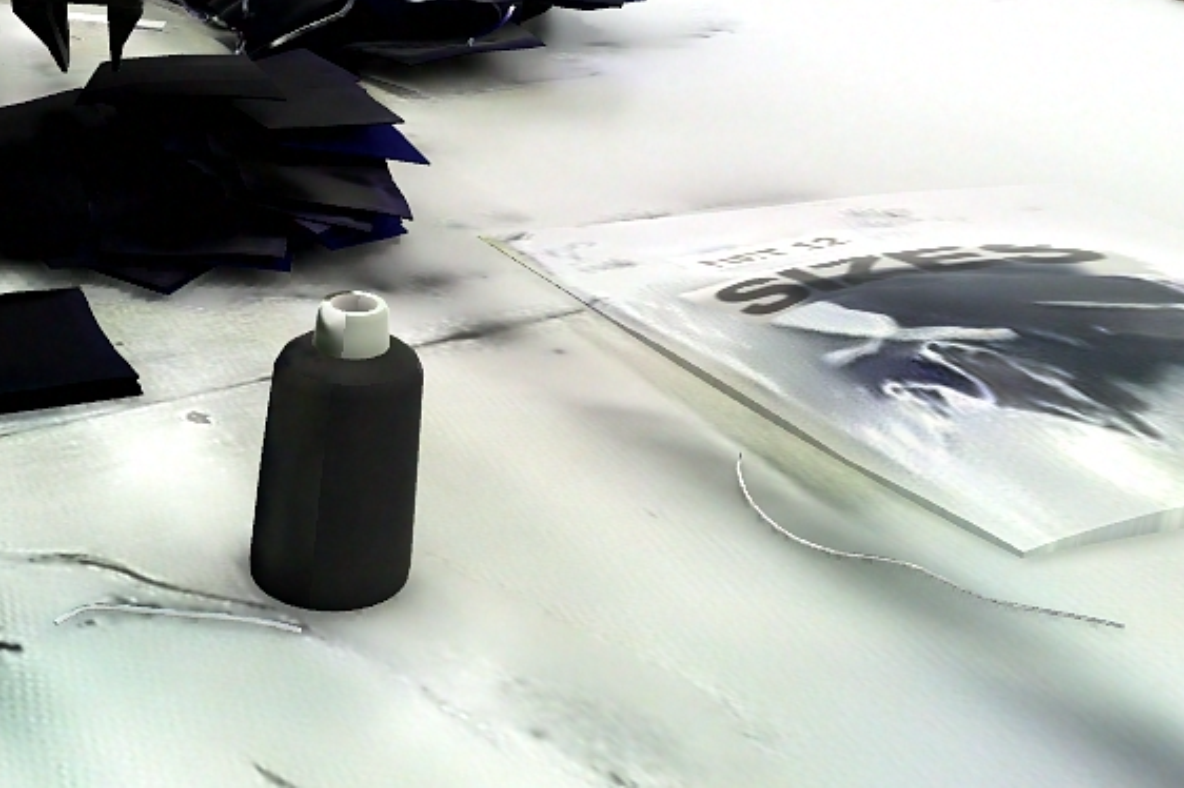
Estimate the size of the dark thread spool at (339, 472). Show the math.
Actual size ≈ 11.9 cm
Edges: (324, 610), (360, 290)
Apparent size = √((360 - 324)² + (610 - 290)²) = 322 px
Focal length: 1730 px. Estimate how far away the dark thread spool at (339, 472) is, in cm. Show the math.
Distance from the camera = focal length · actual size / apparent size = 1730 · 11.9 / 322 = 63.9 cm
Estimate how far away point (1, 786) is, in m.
0.535
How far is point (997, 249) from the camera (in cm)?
99.8
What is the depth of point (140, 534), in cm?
68.2
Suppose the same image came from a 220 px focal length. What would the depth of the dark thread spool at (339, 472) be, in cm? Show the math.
Distance from the camera = focal length · actual size / apparent size = 220 · 11.9 / 322 = 8.1 cm
